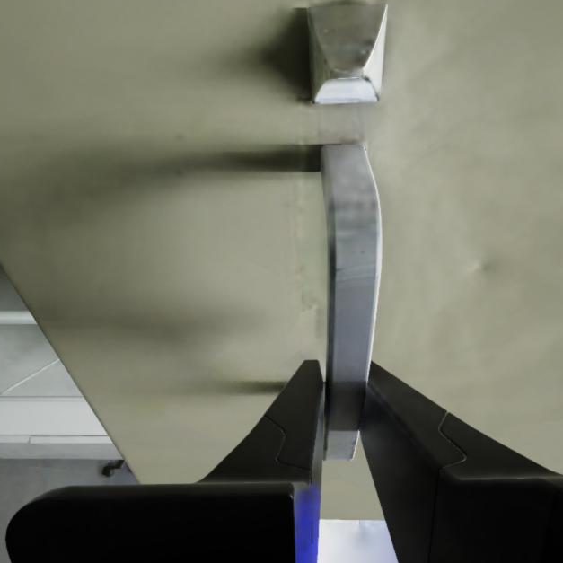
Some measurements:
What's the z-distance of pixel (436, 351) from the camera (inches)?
About 5.2 inches
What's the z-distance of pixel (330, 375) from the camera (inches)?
About 3.5 inches
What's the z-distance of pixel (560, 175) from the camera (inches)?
About 3.6 inches
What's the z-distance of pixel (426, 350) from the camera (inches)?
About 5.2 inches
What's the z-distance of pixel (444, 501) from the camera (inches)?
About 2.3 inches
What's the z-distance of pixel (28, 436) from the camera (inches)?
About 40.8 inches
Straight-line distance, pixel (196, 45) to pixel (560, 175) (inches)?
About 3.2 inches
